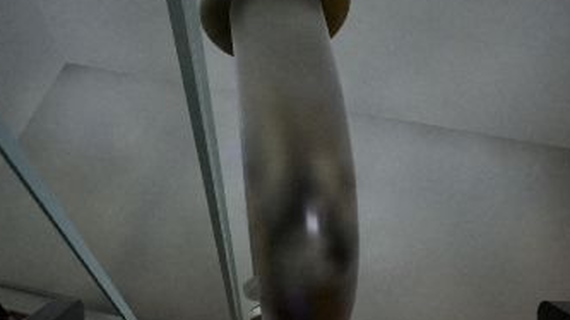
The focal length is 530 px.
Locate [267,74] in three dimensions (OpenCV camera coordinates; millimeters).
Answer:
(-3, -14, 87)

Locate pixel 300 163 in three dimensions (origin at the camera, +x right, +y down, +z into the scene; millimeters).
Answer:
(2, 0, 83)

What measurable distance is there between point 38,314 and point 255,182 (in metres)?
0.043

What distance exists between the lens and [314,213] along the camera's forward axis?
3.30 inches

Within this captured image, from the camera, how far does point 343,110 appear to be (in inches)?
3.50

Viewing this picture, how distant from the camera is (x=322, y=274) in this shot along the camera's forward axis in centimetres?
8.8

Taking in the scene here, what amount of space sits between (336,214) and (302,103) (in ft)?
0.061

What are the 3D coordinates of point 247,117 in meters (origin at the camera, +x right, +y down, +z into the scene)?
(-0.006, -0.007, 0.089)

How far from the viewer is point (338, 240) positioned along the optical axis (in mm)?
86

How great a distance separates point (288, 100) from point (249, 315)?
0.209 meters

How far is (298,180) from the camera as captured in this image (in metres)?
0.083

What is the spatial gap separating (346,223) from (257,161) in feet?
0.058

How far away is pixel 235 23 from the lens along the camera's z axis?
0.099 m

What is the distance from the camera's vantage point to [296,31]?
9.0 cm

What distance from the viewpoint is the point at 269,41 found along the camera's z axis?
3.53 inches

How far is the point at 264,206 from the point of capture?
0.086 metres

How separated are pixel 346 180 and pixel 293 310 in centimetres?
2.5
